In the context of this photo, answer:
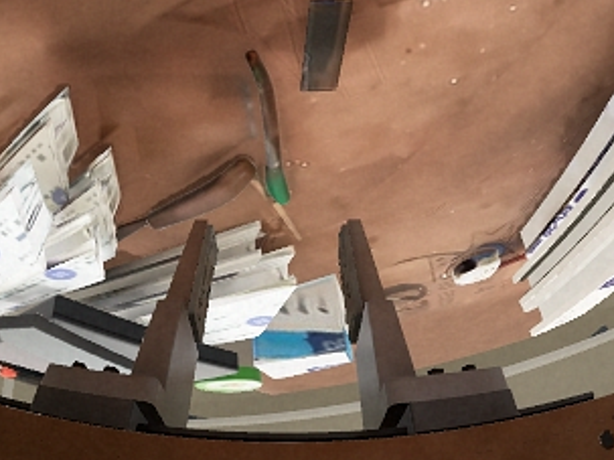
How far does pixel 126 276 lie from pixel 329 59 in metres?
0.311

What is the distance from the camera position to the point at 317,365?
1.585 feet

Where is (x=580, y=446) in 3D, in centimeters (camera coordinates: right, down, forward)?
(5.4, 4.4, 6.3)

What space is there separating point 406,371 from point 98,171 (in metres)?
0.251

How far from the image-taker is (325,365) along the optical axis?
1.597ft

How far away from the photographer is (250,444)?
67 mm

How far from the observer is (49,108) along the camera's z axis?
21.2 cm

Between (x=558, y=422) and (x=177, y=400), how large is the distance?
86 mm

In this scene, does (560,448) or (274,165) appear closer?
(560,448)

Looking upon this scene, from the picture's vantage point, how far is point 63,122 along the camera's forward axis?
0.219 meters

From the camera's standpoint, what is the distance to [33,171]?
8.41 inches

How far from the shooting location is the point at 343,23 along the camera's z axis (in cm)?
20.3

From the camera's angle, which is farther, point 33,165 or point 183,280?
point 33,165

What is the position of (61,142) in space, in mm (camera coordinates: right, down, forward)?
(-147, -50, 216)

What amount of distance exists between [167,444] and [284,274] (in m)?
0.277

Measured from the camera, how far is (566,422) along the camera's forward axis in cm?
6.8

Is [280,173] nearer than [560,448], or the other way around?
[560,448]

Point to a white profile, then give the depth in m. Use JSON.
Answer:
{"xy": [568, 238], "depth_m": 0.362}
